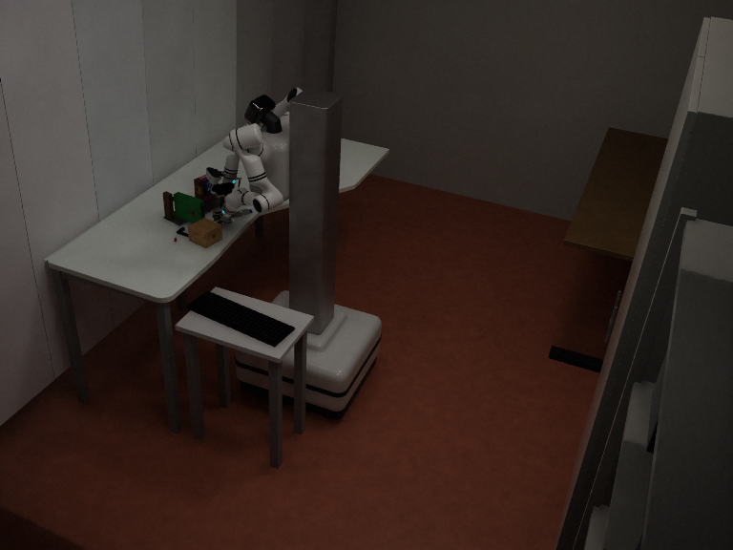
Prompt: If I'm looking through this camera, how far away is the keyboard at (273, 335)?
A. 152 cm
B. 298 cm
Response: B

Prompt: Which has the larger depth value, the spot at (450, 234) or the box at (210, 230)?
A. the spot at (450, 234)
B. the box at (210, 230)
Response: A

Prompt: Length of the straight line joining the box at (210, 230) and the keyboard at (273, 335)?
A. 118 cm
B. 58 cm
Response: B

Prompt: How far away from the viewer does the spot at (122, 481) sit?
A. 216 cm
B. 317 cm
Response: B

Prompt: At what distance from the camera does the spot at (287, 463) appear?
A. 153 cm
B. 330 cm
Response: B

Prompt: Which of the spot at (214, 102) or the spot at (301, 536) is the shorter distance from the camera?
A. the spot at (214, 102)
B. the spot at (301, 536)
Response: B

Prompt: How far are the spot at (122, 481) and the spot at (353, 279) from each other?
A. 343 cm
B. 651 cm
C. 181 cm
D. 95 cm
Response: C

